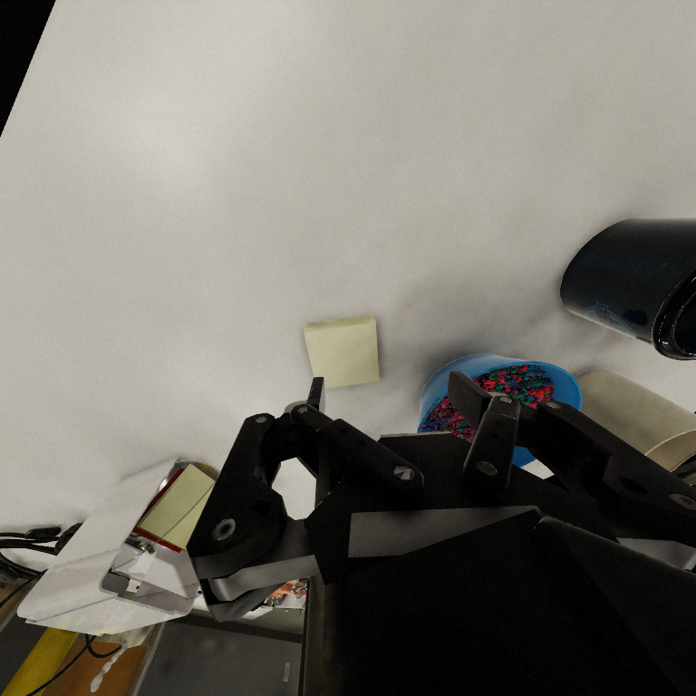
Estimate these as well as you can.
Depth to pixel x=652, y=111, please. about 180 mm
How far from the camera would you say the plastic box at x=112, y=532 is? about 261 mm
distance from camera to pixel x=491, y=574? about 34 mm
Tell me if pixel x=505, y=224 is farther away than pixel x=472, y=5. yes
Say whether pixel x=519, y=9 is located less than 63 mm from the camera that shot this. no
Give me the depth of pixel x=682, y=244. about 164 mm
